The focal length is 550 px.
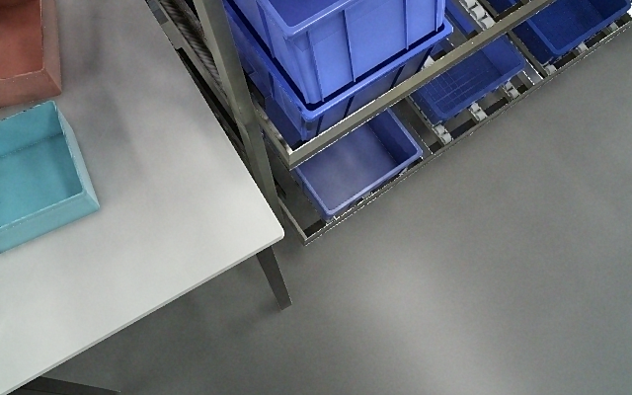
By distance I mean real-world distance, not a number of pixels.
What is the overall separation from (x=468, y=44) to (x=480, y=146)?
78.2cm

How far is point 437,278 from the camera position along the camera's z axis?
1.800 metres

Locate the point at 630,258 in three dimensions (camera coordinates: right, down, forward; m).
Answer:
(1.023, 0.198, 1.802)

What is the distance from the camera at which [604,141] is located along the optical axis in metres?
1.971

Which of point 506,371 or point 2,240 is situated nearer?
point 2,240

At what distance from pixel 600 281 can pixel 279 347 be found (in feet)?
3.430

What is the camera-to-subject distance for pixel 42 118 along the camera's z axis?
117.5 centimetres

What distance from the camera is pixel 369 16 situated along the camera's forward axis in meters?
0.948

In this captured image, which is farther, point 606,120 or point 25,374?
point 606,120

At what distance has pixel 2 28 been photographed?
1.352 m

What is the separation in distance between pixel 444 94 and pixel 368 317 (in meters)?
0.763

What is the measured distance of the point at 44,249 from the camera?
1.126m

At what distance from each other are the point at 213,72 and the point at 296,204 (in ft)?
2.555

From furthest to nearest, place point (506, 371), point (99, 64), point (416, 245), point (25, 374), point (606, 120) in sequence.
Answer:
1. point (606, 120)
2. point (416, 245)
3. point (506, 371)
4. point (99, 64)
5. point (25, 374)

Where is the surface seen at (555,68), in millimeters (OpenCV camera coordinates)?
(812, -437, 1879)

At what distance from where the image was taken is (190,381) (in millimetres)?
1703

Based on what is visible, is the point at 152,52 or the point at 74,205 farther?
the point at 152,52

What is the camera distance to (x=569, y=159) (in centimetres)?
194.9

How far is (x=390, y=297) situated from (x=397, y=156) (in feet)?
1.490

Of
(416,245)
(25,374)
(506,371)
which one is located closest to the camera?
(25,374)

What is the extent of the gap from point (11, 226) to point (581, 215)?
1681 mm

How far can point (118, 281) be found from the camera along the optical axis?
43.03 inches

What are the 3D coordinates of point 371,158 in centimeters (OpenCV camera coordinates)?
(17.5, -12.2, 173.7)
